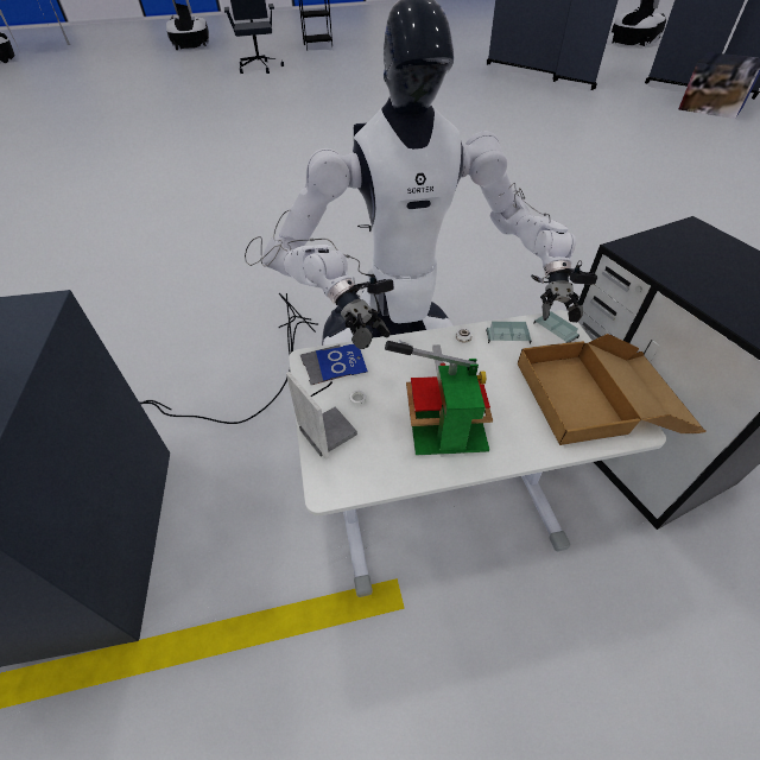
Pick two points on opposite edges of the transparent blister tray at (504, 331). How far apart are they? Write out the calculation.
Real size ≈ 13.6 cm
Endpoints: (487, 331), (529, 332)
Size in pixels = sqrt((529 - 487)^2 + (332 - 331)^2) = 42 px
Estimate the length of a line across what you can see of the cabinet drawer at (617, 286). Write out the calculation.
Real size ≈ 11.0 cm
Endpoints: (611, 296), (629, 270)
Size in pixels = sqrt((629 - 611)^2 + (296 - 270)^2) = 32 px
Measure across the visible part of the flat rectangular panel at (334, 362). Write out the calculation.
Real size ≈ 14.2 cm
Endpoints: (319, 365), (363, 357)
Size in pixels = sqrt((363 - 319)^2 + (365 - 357)^2) = 45 px
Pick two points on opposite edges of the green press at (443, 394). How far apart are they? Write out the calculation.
Real size ≈ 21.0 cm
Endpoints: (408, 400), (485, 389)
Size in pixels = sqrt((485 - 408)^2 + (400 - 389)^2) = 78 px
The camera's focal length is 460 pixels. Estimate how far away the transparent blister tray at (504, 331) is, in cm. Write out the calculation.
Distance from the camera = focal length * real size / size in pixels = 460 * 13.6 / 42 = 149.0 cm
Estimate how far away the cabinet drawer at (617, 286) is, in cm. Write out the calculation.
Distance from the camera = focal length * real size / size in pixels = 460 * 11.0 / 32 = 158.1 cm
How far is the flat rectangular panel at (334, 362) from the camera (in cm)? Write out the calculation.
Distance from the camera = focal length * real size / size in pixels = 460 * 14.2 / 45 = 145.2 cm
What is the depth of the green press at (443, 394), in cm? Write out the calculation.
Distance from the camera = focal length * real size / size in pixels = 460 * 21.0 / 78 = 123.8 cm
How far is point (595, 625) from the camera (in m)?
1.553
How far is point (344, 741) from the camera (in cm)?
135.8
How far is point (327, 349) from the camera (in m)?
1.508
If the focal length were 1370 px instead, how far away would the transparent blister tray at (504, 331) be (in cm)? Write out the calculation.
Distance from the camera = focal length * real size / size in pixels = 1370 * 13.6 / 42 = 443.6 cm
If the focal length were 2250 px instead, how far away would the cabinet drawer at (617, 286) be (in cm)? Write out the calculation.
Distance from the camera = focal length * real size / size in pixels = 2250 * 11.0 / 32 = 773.4 cm
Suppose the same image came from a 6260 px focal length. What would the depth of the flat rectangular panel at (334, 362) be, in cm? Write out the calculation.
Distance from the camera = focal length * real size / size in pixels = 6260 * 14.2 / 45 = 1975.4 cm
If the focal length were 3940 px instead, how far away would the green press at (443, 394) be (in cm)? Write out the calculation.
Distance from the camera = focal length * real size / size in pixels = 3940 * 21.0 / 78 = 1060.8 cm
